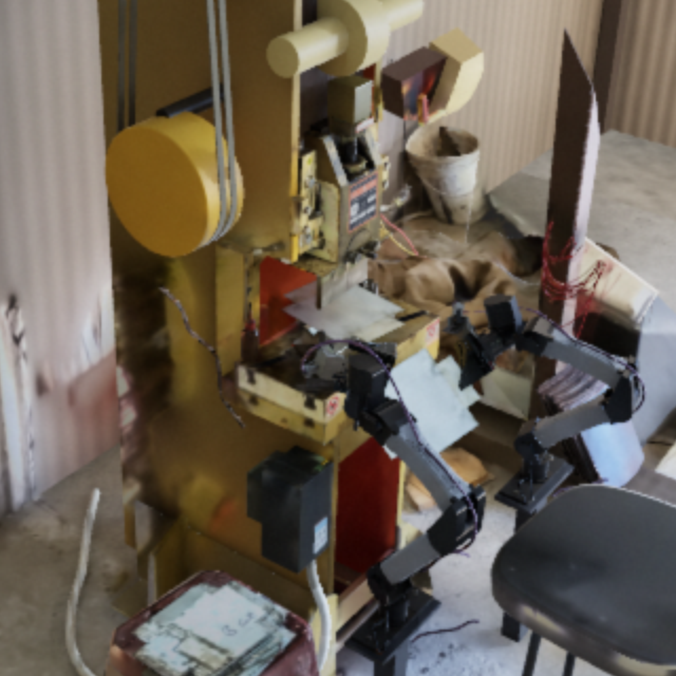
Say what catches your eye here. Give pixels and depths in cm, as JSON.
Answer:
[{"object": "white cable hose", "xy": [87, 539], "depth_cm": 386.1}, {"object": "dark grey stool", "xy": [596, 601], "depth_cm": 267.4}, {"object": "grey sheets", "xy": [184, 626], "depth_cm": 285.6}]

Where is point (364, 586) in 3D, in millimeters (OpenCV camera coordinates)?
(65, 613, 3439)

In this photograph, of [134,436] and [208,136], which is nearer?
[208,136]

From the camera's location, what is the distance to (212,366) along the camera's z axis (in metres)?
3.223

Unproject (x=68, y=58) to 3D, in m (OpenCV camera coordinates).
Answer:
(-0.694, -0.721, 3.544)

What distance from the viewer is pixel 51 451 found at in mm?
4040

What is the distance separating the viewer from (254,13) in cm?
270.6

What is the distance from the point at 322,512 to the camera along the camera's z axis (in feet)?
10.332

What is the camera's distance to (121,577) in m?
3.773

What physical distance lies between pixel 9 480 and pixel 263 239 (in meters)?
1.391

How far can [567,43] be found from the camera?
142.27 inches

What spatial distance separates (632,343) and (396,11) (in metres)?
1.573

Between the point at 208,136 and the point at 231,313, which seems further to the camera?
the point at 231,313

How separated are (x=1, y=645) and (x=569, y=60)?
2.107 m

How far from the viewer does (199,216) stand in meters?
2.679

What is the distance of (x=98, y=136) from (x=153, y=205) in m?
1.068

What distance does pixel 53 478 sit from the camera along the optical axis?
4.092 m

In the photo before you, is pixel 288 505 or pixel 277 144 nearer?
pixel 277 144
